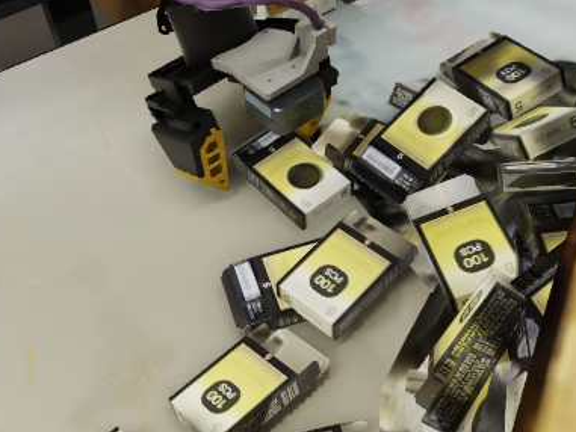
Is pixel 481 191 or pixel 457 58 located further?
pixel 457 58

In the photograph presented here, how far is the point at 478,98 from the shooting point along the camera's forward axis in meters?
0.674

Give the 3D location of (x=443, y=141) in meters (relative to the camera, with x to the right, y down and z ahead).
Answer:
(0.107, -0.052, 0.616)

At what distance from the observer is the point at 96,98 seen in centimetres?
73.0

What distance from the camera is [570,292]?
25.3 centimetres

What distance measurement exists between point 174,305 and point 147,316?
2.0 centimetres

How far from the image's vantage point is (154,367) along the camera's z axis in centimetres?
57.4

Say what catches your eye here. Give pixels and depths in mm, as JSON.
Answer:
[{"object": "small box", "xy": [277, 163], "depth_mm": 652}]

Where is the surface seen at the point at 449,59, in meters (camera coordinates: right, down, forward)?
(0.130, -0.127, 0.714)

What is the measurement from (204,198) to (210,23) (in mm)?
139

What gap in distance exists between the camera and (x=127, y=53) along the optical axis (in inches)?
30.02

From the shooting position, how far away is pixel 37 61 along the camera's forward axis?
2.504 feet

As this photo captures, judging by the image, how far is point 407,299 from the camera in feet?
1.964

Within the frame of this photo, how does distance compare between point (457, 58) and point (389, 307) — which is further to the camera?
point (457, 58)

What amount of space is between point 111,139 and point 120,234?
9.9 cm

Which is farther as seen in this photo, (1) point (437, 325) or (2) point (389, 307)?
(2) point (389, 307)

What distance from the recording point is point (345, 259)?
0.579m

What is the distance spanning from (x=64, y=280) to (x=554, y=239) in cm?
33.1
